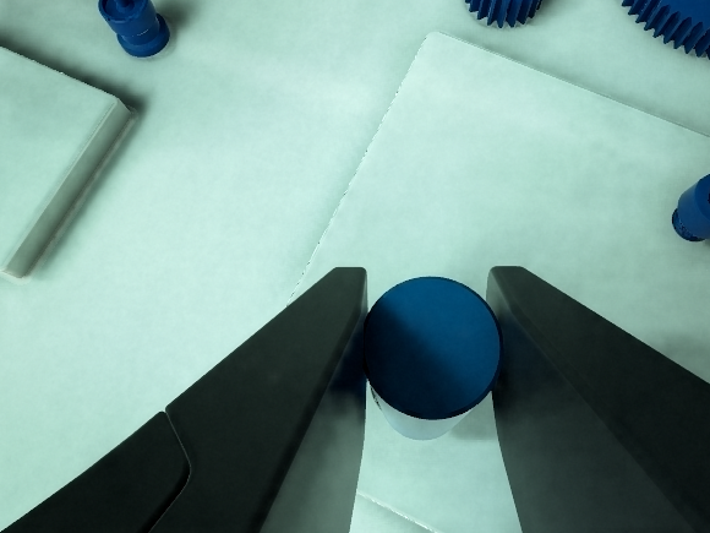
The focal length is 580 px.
How much up-down offset separates the small blue cylinder @ (134, 3) from the TCP's approach line in the tool frame (m)? Answer: 0.030m up
How much approach distance remains between the fingertips and the small blue cylinder @ (134, 3) (m)? Answer: 0.096m
How far should the hand move laterally to line up with the small blue cylinder @ (134, 3) (m)? Answer: 0.069m left
